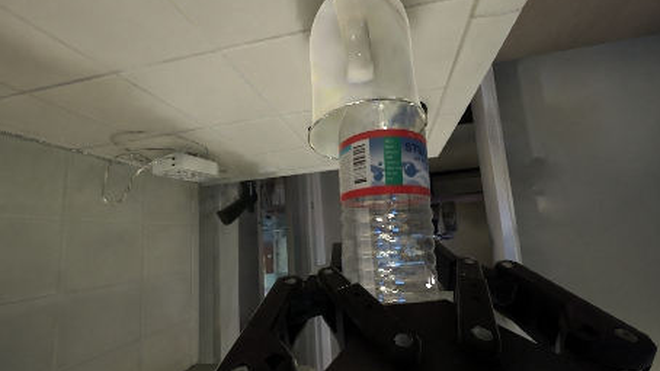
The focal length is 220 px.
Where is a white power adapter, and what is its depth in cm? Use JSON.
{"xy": [182, 163], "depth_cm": 36.8}
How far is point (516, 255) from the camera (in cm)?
133.9
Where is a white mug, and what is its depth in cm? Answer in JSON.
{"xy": [343, 24], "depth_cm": 9.9}
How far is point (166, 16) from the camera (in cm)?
16.6
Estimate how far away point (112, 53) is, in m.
0.19
